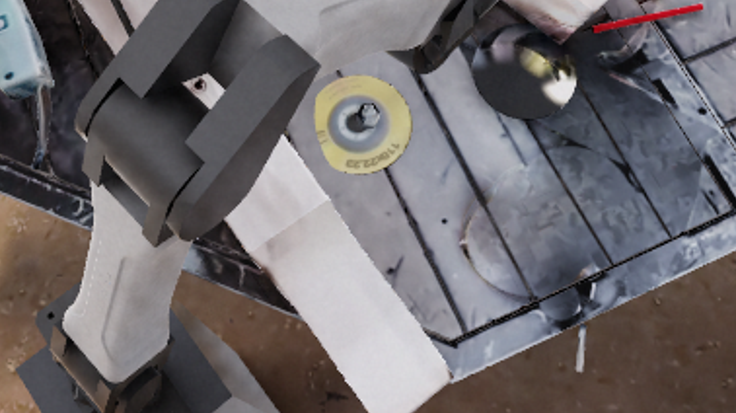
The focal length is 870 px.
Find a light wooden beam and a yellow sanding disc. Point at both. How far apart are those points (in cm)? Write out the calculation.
Light wooden beam: at (376, 361), depth: about 68.9 cm
Yellow sanding disc: at (388, 141), depth: about 84.4 cm
Gap across the image: about 16.5 cm
Depth gap = 84.4 - 68.9 = 15.5 cm
Straight-line distance = sqrt(gap across the image^2 + depth gap^2) = sqrt(16.5^2 + 15.5^2) = 22.6 cm
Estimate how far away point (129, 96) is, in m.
0.471
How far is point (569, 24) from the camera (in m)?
0.834
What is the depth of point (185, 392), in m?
0.760
